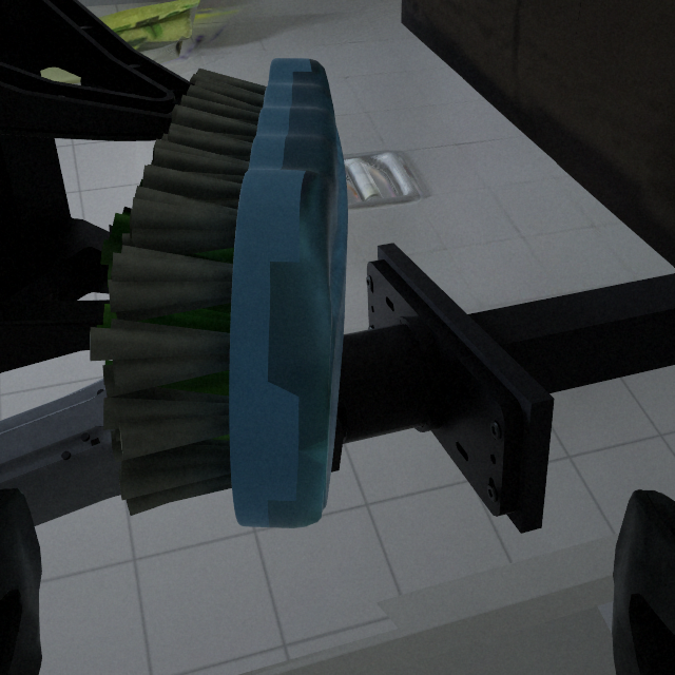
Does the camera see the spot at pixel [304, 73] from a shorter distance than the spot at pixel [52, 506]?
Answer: yes
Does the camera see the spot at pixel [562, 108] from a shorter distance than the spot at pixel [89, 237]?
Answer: no
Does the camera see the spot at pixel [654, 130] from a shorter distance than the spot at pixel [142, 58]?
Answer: no
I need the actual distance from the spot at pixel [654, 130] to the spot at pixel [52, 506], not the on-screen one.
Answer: approx. 34.2 cm
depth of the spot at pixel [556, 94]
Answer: approx. 31.0 cm
